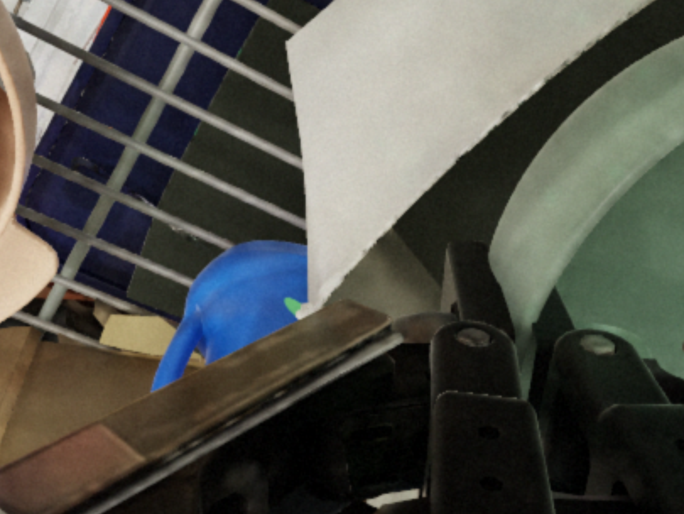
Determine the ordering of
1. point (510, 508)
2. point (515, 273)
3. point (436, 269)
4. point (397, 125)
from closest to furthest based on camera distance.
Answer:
point (510, 508) → point (515, 273) → point (397, 125) → point (436, 269)

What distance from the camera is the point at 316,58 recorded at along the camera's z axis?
0.248m

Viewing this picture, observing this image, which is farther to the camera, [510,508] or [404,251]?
[404,251]

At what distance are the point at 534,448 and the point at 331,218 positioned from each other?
0.091m

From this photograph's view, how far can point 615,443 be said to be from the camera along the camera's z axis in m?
0.104

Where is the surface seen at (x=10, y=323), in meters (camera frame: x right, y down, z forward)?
(-0.271, 0.054, 0.741)

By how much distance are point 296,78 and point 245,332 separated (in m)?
0.078

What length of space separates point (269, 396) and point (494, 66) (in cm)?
8.5

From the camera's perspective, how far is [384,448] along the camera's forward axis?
0.124 meters

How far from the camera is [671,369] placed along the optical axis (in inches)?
8.43

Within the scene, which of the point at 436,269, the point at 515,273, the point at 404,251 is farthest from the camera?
the point at 404,251

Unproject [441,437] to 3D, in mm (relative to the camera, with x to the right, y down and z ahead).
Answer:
(11, 20, 99)

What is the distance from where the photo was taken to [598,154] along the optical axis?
5.40 inches

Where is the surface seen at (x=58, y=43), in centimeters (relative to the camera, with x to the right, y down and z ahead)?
(-8.7, -6.5, 27.3)

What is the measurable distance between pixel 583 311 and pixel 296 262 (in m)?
0.111

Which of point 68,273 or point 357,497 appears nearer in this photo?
point 357,497

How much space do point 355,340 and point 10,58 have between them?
0.151 meters

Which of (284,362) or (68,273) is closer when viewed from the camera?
(284,362)

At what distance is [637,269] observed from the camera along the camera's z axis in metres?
0.201

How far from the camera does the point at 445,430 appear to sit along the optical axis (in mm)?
100

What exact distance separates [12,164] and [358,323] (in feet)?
0.582

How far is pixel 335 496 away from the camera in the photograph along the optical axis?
0.419 feet

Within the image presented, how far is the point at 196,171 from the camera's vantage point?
30.0 cm
